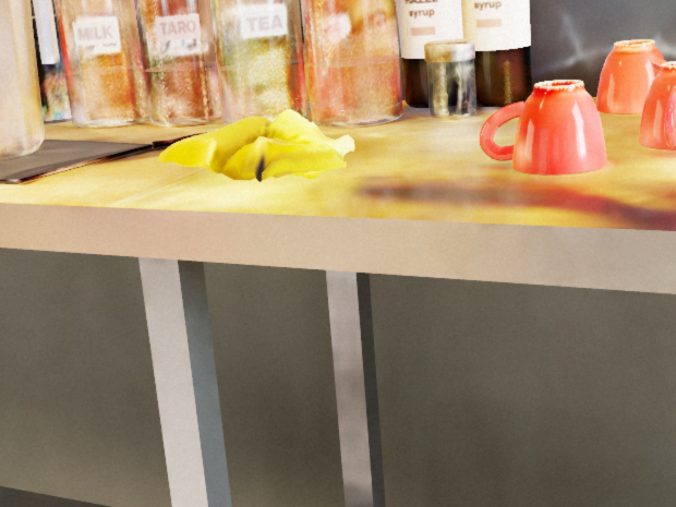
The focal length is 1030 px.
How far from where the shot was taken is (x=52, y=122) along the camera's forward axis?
1.130 m

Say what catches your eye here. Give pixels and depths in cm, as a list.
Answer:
- yellow cloth (265, 155): 70.8 cm
- jar (246, 5): 95.6 cm
- small shaker (445, 77): 93.9 cm

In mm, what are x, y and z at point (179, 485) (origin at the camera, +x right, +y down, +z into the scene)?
(-129, 188, 831)

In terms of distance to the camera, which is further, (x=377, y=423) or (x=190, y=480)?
(x=377, y=423)

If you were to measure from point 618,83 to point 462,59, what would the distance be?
0.138 meters

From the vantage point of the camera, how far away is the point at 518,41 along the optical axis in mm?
974

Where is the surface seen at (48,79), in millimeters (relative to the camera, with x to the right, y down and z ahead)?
(-316, -191, 1114)

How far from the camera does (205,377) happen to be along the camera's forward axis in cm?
81.2

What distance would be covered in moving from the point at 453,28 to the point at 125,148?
1.100 feet

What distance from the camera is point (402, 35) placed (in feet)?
3.319

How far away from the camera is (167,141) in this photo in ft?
3.030

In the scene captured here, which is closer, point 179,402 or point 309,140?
point 309,140

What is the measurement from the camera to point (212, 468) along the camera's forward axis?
2.716 feet

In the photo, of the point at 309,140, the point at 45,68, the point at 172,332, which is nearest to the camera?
the point at 309,140

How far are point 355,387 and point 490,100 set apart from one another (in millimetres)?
347

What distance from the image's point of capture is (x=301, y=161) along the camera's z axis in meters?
0.702

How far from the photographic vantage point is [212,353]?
0.819 meters

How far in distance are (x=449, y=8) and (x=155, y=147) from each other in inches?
12.31
